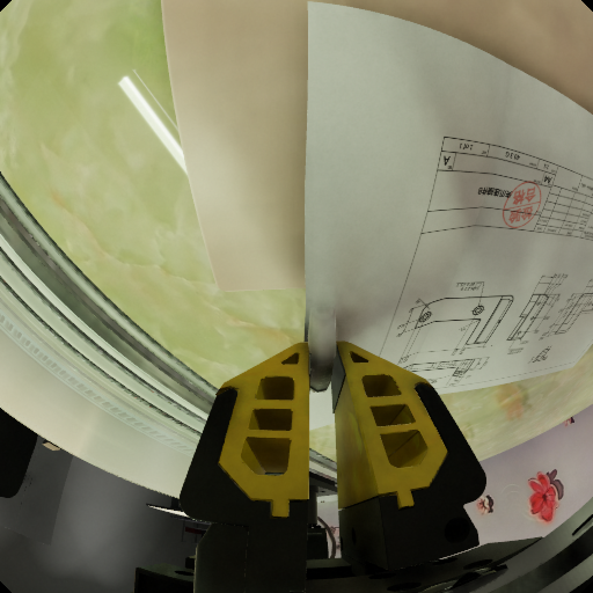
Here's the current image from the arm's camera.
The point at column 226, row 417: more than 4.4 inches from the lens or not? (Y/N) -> N
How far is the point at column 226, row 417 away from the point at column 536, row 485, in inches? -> 27.5 inches
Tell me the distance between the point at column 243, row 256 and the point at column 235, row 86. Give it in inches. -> 2.6 inches
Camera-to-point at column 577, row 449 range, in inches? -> 12.9 inches
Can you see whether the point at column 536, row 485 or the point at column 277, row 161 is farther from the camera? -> the point at column 536, row 485
